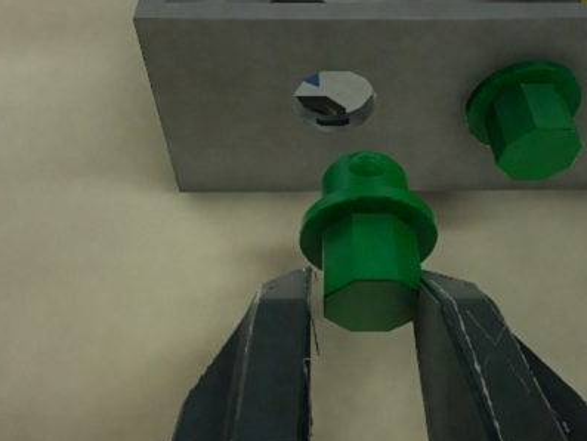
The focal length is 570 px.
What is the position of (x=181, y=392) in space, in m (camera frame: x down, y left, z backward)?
(0.038, 0.025, -0.128)

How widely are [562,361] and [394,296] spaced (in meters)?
0.061

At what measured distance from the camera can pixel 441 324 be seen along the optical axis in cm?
7.7

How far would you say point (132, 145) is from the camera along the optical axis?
173mm

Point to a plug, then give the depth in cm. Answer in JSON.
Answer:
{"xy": [370, 255], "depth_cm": 9.5}

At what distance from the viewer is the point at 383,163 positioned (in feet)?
0.353

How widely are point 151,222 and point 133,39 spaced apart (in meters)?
0.084

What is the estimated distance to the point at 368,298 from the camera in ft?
0.314

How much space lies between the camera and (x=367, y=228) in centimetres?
9.8

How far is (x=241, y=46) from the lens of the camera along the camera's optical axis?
0.120 meters

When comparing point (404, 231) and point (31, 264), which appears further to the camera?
point (31, 264)

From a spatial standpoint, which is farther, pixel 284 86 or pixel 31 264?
pixel 31 264

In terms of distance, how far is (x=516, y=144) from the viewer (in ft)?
0.390

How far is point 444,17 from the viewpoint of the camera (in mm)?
114

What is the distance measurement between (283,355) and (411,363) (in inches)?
2.79

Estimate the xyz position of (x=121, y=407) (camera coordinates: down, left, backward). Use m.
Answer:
(0.040, 0.037, -0.127)

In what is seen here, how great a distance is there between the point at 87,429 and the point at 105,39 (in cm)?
13.7

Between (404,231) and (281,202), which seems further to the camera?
(281,202)
